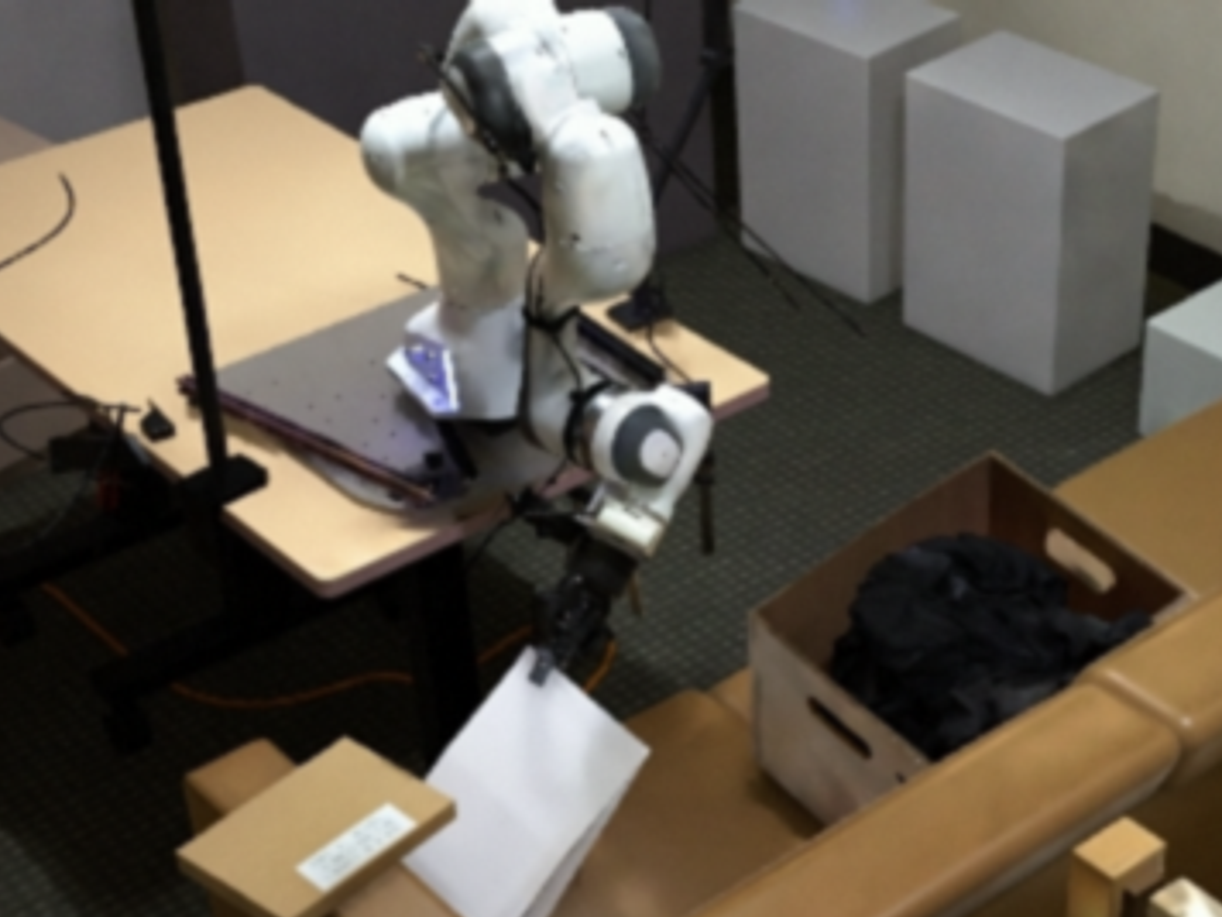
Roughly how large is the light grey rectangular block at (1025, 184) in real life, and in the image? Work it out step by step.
Real size ≈ 60.2 cm
Edges: (1010, 377), (1036, 44)
Size in pixels = √((1036 - 1010)² + (377 - 44)²) = 334 px
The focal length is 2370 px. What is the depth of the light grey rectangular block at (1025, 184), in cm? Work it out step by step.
Depth = focal length × real size / size in pixels = 2370 × 60.2 / 334 = 427.2 cm
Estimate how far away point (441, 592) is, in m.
2.87
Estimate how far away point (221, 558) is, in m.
2.82
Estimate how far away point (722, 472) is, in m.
4.20
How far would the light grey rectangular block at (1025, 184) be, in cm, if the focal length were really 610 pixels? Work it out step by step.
Depth = focal length × real size / size in pixels = 610 × 60.2 / 334 = 109.9 cm
